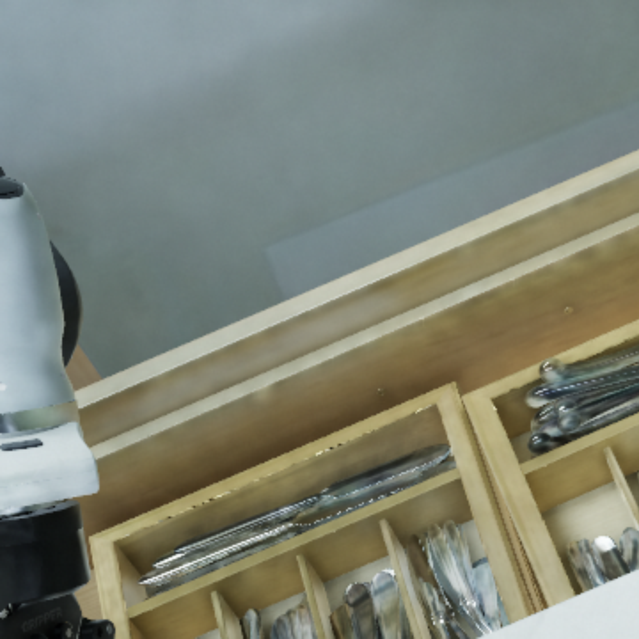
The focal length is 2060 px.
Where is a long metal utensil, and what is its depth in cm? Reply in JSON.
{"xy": [178, 568], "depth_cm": 154.6}
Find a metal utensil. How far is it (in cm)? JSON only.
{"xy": [570, 425], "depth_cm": 148.4}
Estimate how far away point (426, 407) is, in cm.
154.8
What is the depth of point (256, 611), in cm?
150.7
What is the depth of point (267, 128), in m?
2.162
